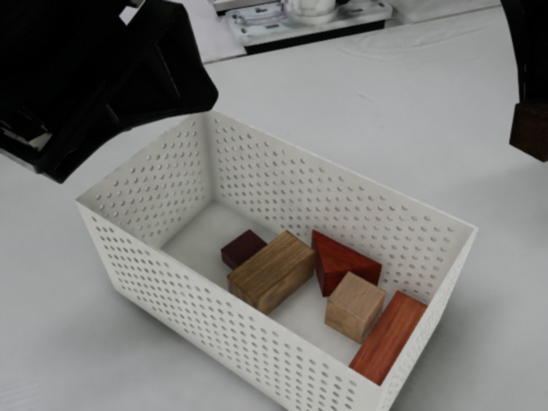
(1) Which object lies further away from the lens, the small light brown cube located at (354, 293) or the surface at (191, 293)?
Solution: The small light brown cube located at (354, 293)
(2) Camera distance of the light brown wood block located at (261, 287)? A rough figure will do.
Solution: ~35 cm
(3) Does the surface at (360, 55) lie farther from the camera than the surface at (194, 267)?
Solution: Yes
(4) In this photo, does the surface at (237, 283) lie less than 20 cm from the point the shot was taken from?
Solution: No
